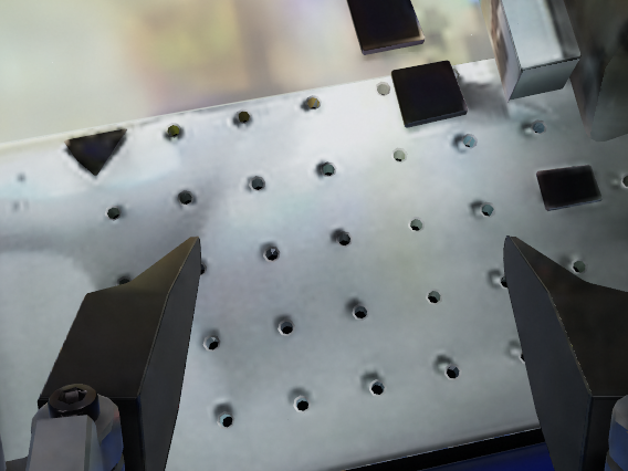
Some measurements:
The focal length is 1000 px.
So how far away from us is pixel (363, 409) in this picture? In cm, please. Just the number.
31.9
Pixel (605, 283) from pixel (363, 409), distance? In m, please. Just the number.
0.090
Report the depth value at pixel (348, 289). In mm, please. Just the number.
329
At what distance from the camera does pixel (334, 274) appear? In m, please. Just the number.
0.331
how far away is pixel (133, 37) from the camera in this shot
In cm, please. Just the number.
35.4
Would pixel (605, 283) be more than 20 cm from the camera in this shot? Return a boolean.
True
